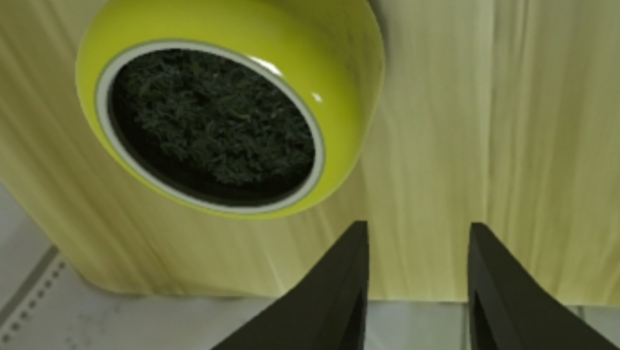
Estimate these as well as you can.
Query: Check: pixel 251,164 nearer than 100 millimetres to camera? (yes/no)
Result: No.
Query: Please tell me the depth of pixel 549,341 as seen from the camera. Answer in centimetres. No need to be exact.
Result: 6
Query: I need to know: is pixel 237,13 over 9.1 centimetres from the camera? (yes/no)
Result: Yes.
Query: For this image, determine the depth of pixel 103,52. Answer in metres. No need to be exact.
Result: 0.21
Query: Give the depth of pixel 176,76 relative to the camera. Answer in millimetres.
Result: 237
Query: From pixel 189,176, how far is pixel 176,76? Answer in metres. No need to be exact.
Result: 0.07
